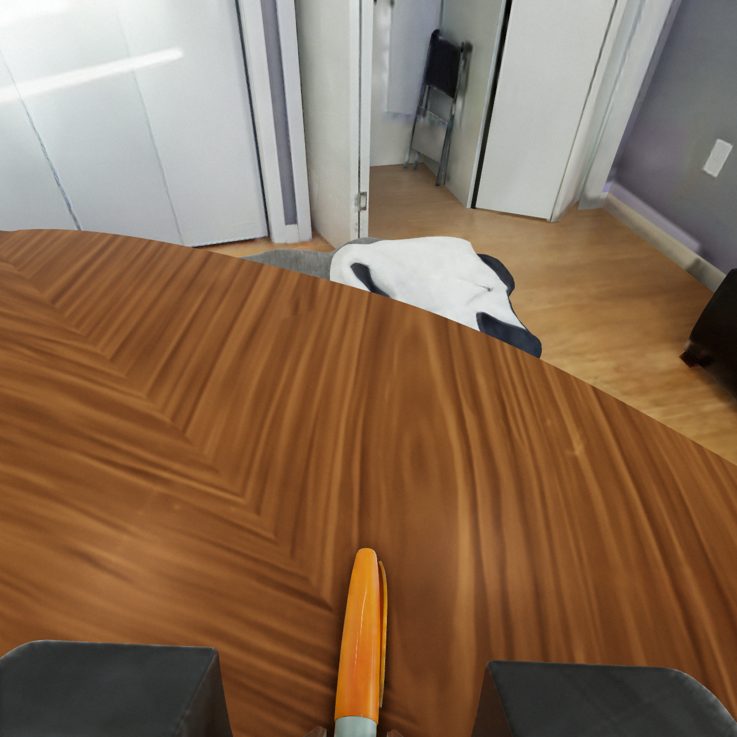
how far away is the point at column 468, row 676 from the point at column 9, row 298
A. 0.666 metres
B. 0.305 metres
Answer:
B.
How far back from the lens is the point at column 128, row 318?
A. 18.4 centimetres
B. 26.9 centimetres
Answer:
B.
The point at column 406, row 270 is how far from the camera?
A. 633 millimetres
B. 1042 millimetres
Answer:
B.
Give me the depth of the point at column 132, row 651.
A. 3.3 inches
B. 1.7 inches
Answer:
B.
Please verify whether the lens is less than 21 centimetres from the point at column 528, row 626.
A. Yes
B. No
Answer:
A.
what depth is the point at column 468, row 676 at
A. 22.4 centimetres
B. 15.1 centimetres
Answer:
B.
